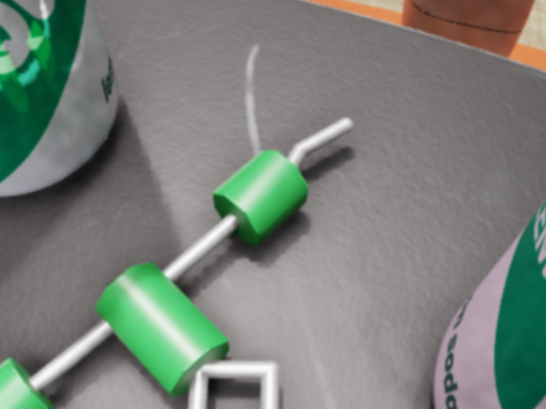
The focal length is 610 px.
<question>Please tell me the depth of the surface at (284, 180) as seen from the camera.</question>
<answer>roughly 12.7 centimetres</answer>
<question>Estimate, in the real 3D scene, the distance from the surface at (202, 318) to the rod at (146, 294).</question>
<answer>roughly 1.2 centimetres</answer>
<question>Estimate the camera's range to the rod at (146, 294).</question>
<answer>roughly 11.3 centimetres</answer>
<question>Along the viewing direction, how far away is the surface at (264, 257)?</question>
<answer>roughly 13.4 centimetres</answer>
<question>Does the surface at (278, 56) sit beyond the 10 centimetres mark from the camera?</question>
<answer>yes</answer>
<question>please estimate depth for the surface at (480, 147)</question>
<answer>roughly 15.0 centimetres</answer>
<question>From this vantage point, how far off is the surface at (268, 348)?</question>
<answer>roughly 12.4 centimetres</answer>
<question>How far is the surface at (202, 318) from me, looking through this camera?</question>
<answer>roughly 11.4 centimetres</answer>
